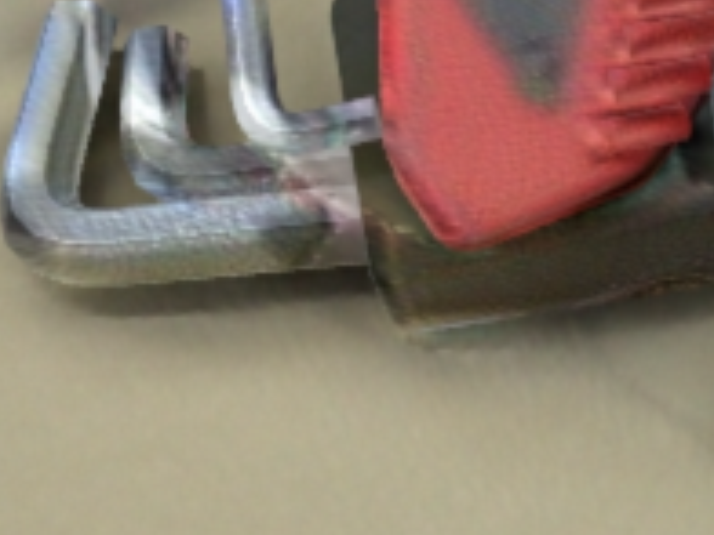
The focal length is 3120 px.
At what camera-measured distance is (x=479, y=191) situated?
16.36 inches

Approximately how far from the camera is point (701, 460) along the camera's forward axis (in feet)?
1.365

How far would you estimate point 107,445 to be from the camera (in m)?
0.439

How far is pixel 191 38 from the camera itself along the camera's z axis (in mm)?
475

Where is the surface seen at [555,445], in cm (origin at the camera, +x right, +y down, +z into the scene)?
(2.7, 2.4, 42.2)

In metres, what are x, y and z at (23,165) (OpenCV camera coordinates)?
(-0.048, -0.015, 0.454)

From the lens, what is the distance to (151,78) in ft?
1.508

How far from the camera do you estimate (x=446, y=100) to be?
0.422 m

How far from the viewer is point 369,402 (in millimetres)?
433

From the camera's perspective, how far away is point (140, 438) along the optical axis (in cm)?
43.9

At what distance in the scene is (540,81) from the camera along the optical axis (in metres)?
0.421
